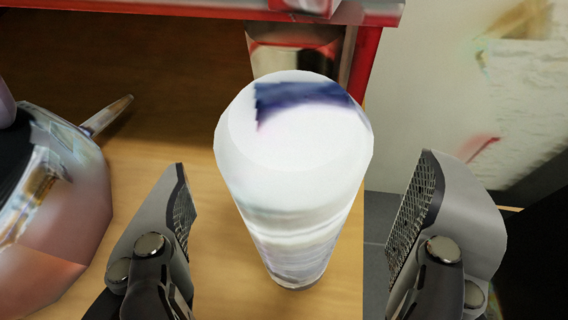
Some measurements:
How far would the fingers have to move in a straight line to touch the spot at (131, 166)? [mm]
254 millimeters
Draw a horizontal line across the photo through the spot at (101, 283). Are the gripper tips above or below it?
above
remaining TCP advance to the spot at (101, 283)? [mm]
7 millimeters
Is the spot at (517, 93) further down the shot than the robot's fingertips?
no
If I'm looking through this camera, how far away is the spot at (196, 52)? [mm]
413 millimeters
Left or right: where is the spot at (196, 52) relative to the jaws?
left
